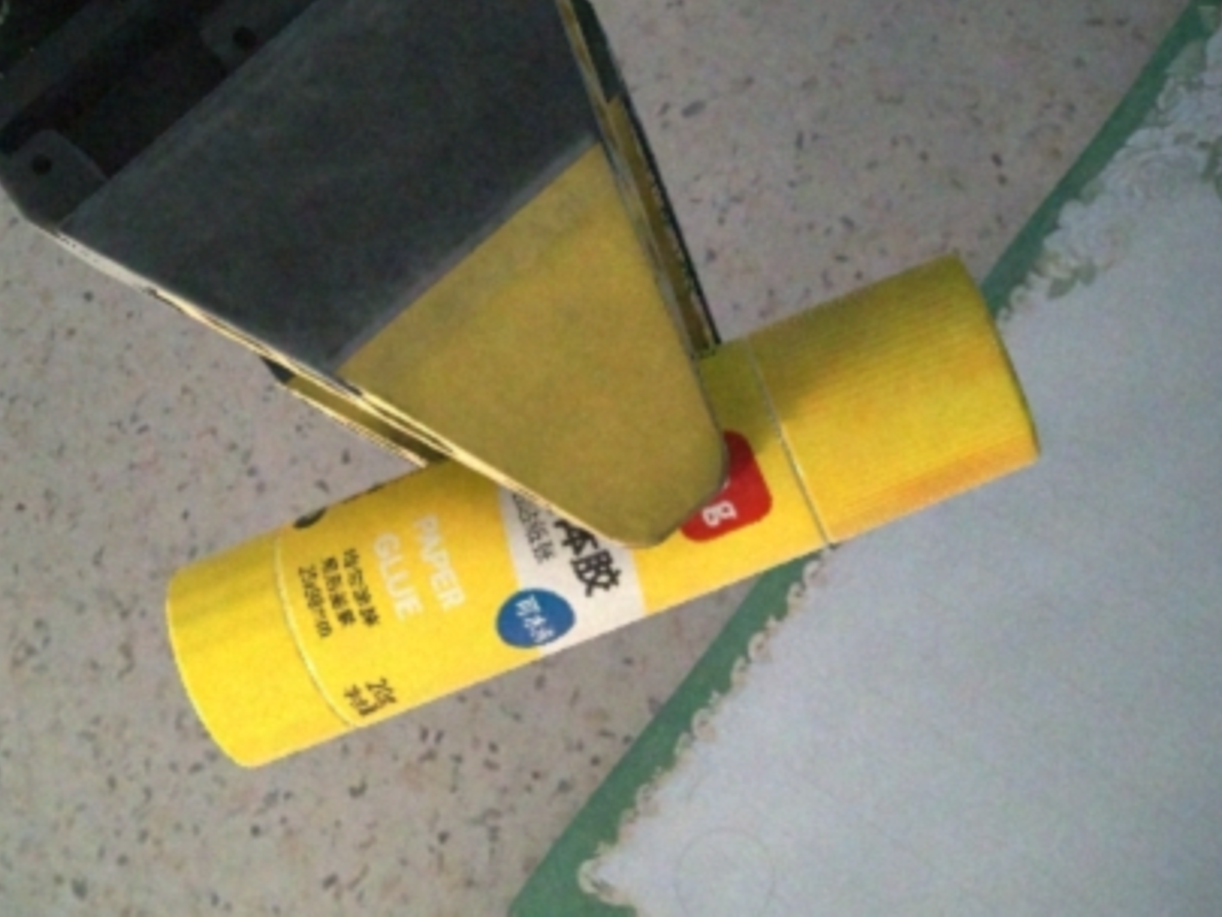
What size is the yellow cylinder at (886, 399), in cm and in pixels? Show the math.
Real span ≈ 2.5 cm
Edge pixels: (785, 440), (1007, 351)
Span in the image = sqrt((1007 - 785)^2 + (440 - 351)^2) = 239 px
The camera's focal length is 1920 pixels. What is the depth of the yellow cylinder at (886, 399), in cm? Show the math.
Depth = focal length * real span / span in the image = 1920 * 2.5 / 239 = 20.1 cm
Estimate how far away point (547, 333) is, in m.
0.189
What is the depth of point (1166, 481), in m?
0.330
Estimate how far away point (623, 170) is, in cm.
20.3
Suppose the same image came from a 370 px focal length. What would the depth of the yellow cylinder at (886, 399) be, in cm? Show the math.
Depth = focal length * real span / span in the image = 370 * 2.5 / 239 = 3.9 cm
